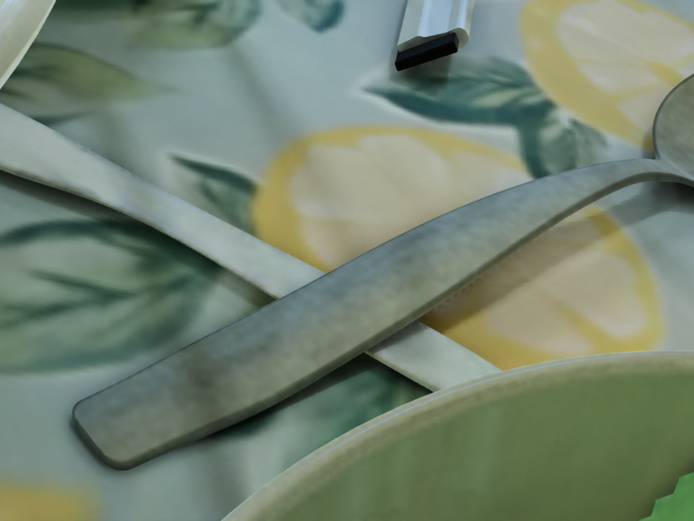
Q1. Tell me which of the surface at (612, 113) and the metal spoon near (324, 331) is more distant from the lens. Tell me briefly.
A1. Looks like the surface at (612, 113).

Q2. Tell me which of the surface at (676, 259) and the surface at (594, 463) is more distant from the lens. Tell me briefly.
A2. Looks like the surface at (676, 259).

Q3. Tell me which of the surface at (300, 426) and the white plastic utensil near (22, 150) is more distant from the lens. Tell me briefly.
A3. Looks like the white plastic utensil near (22, 150).

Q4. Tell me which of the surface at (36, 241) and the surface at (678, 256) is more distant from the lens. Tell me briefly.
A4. Looks like the surface at (678, 256).

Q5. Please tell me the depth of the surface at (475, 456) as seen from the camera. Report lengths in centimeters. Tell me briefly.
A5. Close to 11.2 centimeters.

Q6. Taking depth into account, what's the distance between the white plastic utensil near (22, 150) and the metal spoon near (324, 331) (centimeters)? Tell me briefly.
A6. Somewhere around 6.8 centimeters.

